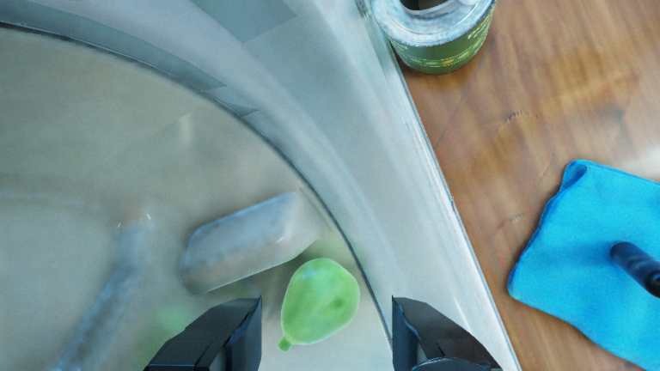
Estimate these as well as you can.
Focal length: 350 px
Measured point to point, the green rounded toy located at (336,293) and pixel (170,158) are 0.090 m apart.
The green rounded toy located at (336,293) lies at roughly 0.151 m from the camera.
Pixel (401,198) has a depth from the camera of 0.176 m.
